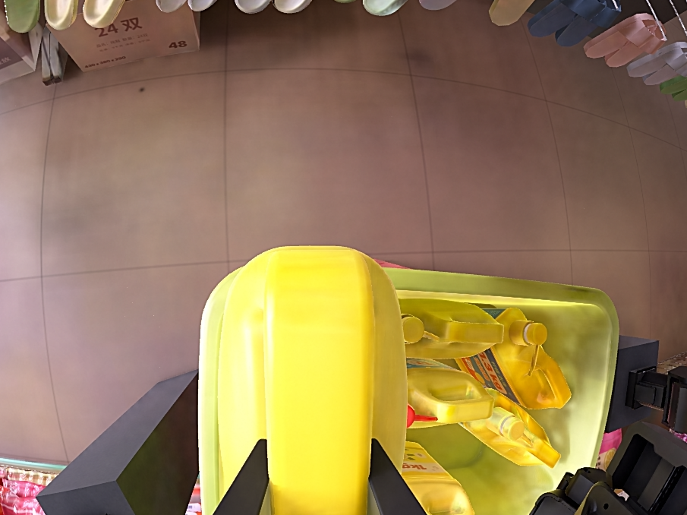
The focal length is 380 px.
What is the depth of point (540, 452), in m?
0.40
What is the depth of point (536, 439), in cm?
40.0
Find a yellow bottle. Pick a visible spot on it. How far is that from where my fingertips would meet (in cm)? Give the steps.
Where the fingertips would meet: pixel (309, 449), depth ~ 9.7 cm
Yellow bottle: pixel (283, 368), depth ~ 7.6 cm
Ahead = object depth - fingertip depth = 7.6 - 9.7 = -2.1 cm
Right of the fingertips ~ -0.5 cm
Down from the fingertips ~ -2.7 cm
Total distance = sqrt(ahead**2 + right**2 + down**2) = sqrt((-2.1)**2 + (-0.5)**2 + (-2.7)**2) = 3.5 cm
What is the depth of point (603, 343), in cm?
38.4
